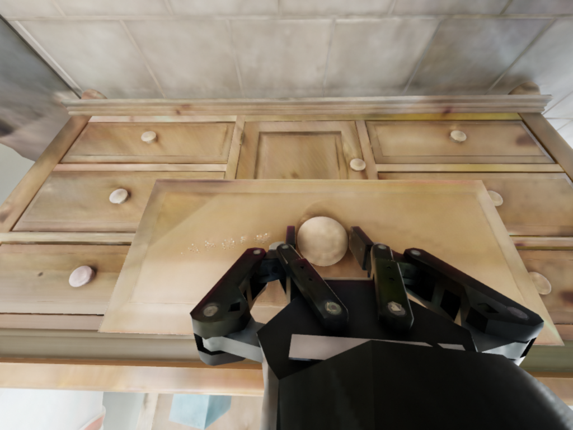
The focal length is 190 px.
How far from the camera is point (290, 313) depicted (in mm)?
79

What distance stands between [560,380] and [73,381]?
2.612 ft

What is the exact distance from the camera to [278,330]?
7.2cm

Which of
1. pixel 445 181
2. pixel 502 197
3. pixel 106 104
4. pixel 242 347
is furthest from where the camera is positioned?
pixel 106 104

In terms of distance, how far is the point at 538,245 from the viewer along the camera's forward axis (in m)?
0.442

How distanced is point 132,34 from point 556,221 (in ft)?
4.217

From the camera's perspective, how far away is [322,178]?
0.545 m

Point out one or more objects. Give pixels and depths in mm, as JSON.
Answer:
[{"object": "wooden furniture", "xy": [155, 150], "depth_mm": 599}]

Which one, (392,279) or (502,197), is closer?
(392,279)

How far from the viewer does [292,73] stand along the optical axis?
66.0cm

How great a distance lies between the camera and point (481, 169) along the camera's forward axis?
550 millimetres

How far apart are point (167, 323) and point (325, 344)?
0.513 feet

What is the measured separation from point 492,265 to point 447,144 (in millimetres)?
590

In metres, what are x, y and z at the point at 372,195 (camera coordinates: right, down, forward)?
(0.093, -0.021, 0.201)

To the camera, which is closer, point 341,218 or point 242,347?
point 242,347

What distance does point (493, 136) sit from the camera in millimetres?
597

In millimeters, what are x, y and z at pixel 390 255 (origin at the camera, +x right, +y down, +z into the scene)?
(64, 25, 115)

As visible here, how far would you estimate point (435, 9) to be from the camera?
1.687ft
